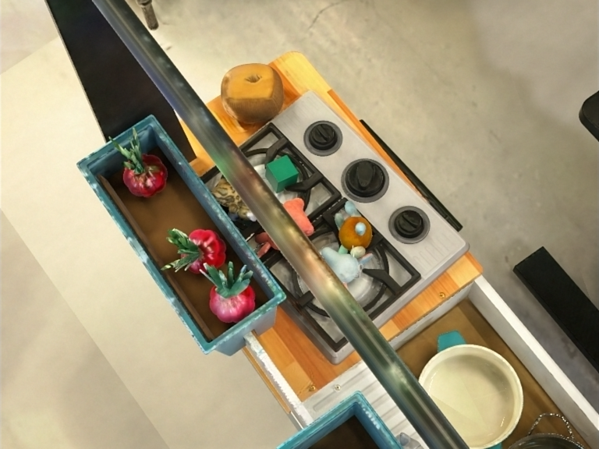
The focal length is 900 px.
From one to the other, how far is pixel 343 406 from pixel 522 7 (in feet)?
4.164

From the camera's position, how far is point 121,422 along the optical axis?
162.5 centimetres

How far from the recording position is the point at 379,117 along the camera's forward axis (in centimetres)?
181.6

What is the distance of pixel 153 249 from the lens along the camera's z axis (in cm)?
98.2

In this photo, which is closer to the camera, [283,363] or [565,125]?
[283,363]

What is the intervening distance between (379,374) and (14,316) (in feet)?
4.271

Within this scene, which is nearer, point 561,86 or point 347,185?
point 347,185

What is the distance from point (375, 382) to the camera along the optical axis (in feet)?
3.449

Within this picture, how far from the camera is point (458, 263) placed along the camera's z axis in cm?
109.8

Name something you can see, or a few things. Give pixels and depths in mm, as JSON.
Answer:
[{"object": "stove knob", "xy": [360, 175], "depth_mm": 1106}, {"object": "green block", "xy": [288, 175], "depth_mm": 1094}, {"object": "radish", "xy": [141, 180], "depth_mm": 973}]

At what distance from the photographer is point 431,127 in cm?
180.2

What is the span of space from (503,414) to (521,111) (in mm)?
853

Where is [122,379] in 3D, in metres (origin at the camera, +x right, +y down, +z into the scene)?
(-0.325, 0.285, 1.653)

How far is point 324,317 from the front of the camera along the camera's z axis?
1.066 m

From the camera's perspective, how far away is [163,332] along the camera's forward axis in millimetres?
1680

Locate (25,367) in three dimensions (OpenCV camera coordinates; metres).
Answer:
(-0.509, 0.266, 1.670)

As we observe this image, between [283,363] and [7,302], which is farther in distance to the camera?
[7,302]

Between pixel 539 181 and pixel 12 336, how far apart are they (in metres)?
1.052
